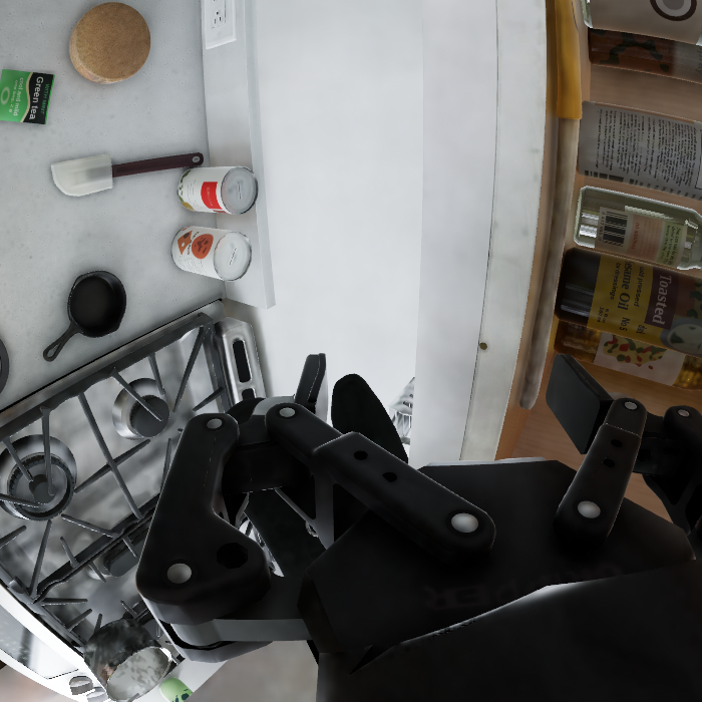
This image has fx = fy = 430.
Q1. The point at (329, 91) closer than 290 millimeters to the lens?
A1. no

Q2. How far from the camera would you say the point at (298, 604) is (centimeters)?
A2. about 6.8 centimeters

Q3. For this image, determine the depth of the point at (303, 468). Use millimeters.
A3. about 115 millimeters

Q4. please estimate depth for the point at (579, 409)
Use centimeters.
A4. about 13.1 centimeters

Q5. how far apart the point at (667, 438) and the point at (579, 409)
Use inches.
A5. about 1.3 inches

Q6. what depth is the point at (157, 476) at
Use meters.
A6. about 0.751 meters

